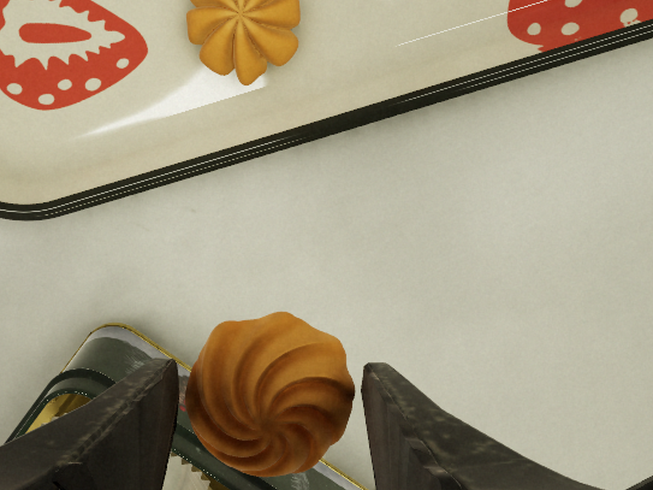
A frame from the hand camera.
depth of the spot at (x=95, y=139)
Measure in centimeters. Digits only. 23.0
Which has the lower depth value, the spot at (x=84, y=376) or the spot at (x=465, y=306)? spot at (x=84, y=376)
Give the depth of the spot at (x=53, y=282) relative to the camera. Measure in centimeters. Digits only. 24.9
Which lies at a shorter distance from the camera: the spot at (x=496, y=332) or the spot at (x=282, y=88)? spot at (x=282, y=88)
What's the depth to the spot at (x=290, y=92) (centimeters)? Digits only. 22.9
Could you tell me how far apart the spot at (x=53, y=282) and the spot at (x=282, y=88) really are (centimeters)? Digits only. 12.6
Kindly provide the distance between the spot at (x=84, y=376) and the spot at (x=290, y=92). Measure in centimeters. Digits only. 13.0
